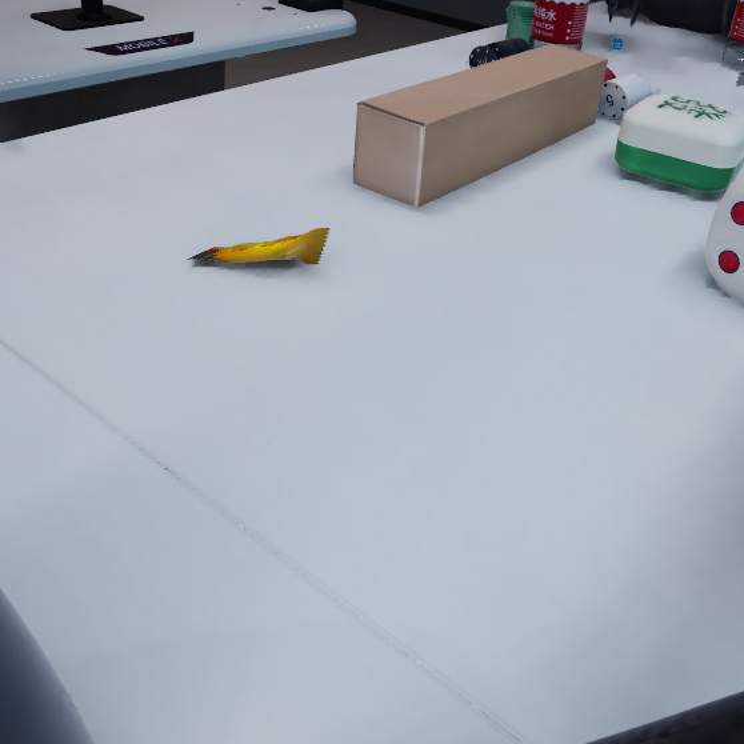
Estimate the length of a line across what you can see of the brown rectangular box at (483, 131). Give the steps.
Physical span ≈ 9.3 cm
Edges: (465, 70), (495, 171)
Span in pixels = √((495 − 465)² + (171 − 70)²) = 105 px
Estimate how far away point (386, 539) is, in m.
0.33
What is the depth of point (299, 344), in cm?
44.6
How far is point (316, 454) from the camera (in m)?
0.37
